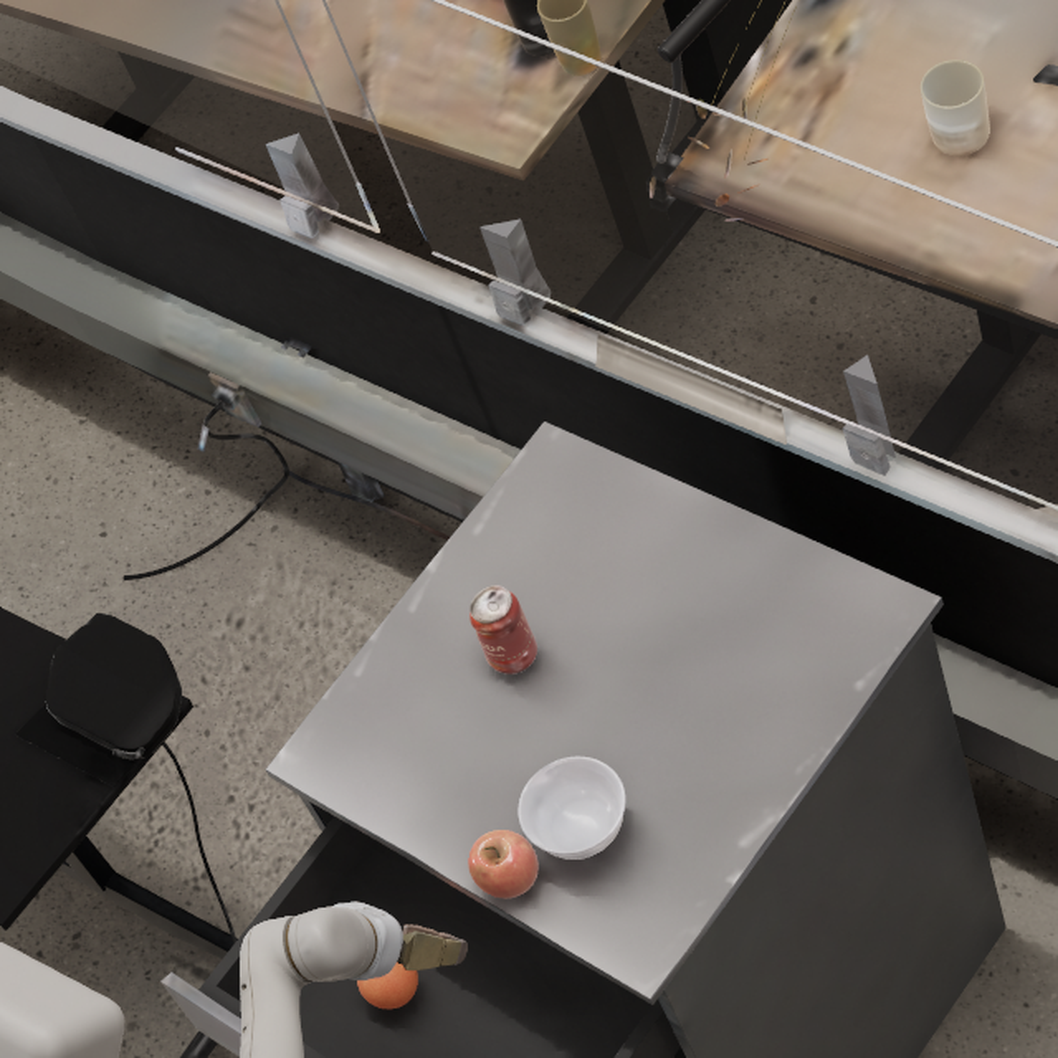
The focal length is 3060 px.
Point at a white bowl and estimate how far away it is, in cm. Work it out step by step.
Pixel: (551, 800)
Edges: (519, 808), (624, 808)
Size in the image = 624 - 519 = 105 px
True size: about 12.6 cm
Distance from the camera = focal length * true size / size in the image = 3060 * 12.6 / 105 = 367.2 cm
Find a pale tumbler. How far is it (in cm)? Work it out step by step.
Pixel: (951, 126)
Edges: (949, 59), (961, 155)
Size in the image = sqrt((961 - 949)^2 + (155 - 59)^2) = 97 px
True size: about 13.3 cm
Distance from the camera = focal length * true size / size in the image = 3060 * 13.3 / 97 = 419.6 cm
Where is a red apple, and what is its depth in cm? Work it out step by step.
Pixel: (491, 860)
Edges: (477, 838), (528, 889)
Size in the image = sqrt((528 - 477)^2 + (889 - 838)^2) = 72 px
True size: about 8.5 cm
Distance from the camera = focal length * true size / size in the image = 3060 * 8.5 / 72 = 361.2 cm
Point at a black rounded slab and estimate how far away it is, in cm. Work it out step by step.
Pixel: (106, 688)
Edges: (87, 737), (146, 633)
Size in the image = sqrt((146 - 87)^2 + (737 - 633)^2) = 120 px
True size: about 16.9 cm
Distance from the camera = focal length * true size / size in the image = 3060 * 16.9 / 120 = 430.9 cm
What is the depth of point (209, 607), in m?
5.082
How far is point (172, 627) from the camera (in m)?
5.078
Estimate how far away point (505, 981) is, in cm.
384.6
